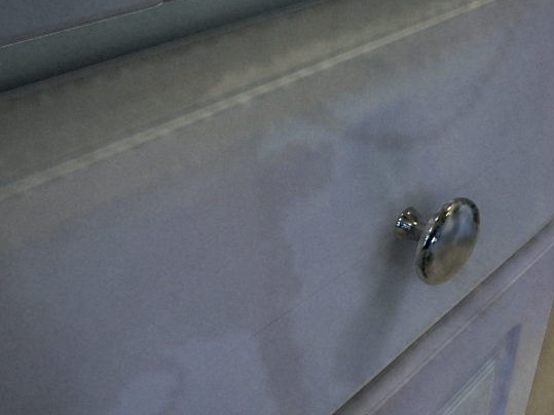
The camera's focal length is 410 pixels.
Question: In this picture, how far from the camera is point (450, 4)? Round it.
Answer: 12cm

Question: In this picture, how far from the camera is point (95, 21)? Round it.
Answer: 7cm

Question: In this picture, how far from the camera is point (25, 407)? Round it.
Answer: 9cm

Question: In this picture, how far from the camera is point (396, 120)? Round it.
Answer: 12cm

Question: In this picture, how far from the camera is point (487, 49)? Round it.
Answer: 14cm

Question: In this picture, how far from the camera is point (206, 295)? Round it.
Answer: 10cm

